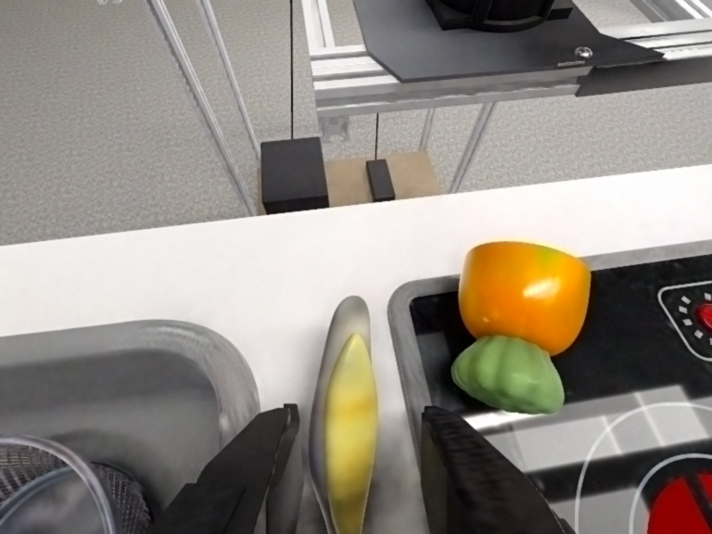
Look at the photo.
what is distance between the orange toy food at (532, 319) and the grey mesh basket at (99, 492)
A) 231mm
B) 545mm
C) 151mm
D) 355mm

C

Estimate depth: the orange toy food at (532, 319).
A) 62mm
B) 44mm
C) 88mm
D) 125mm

C

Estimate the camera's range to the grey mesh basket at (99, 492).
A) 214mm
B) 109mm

B

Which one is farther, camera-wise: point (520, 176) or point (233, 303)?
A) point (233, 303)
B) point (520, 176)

B

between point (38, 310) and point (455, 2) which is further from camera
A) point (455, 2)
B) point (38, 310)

A

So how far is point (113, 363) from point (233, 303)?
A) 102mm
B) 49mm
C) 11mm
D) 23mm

B

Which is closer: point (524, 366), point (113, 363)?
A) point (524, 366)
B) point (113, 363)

A

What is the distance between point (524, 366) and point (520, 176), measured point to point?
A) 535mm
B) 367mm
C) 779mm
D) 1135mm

D

